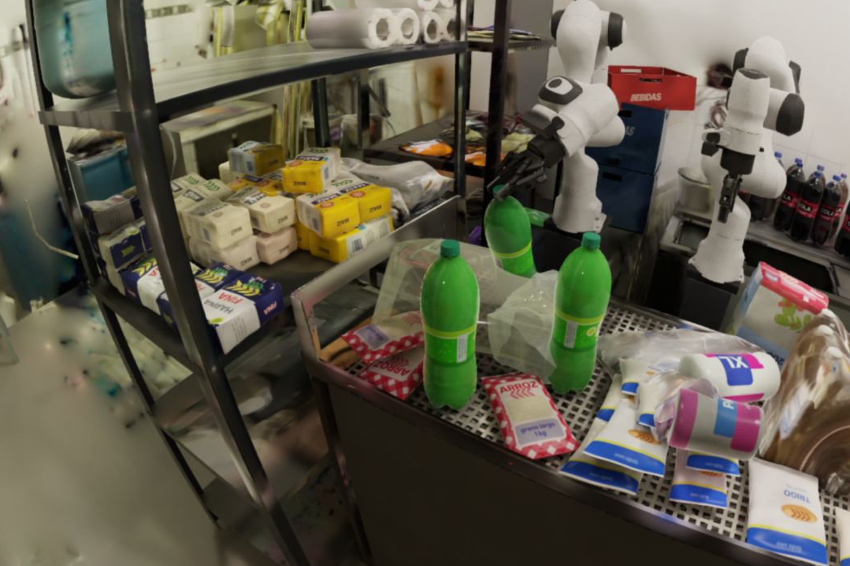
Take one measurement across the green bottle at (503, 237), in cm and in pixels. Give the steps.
True size ≈ 10.0 cm
Edge pixels: (486, 240), (531, 234)
Size in pixels = √((531 − 486)² + (240 − 234)²) = 45 px
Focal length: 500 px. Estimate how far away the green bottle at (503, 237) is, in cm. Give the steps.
Distance from the camera = focal length × true size / size in pixels = 500 × 10.0 / 45 = 111.1 cm
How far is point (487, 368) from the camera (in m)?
1.073
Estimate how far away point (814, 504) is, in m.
0.707
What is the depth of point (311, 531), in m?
1.477
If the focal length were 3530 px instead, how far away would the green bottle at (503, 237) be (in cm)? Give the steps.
Distance from the camera = focal length × true size / size in pixels = 3530 × 10.0 / 45 = 784.4 cm
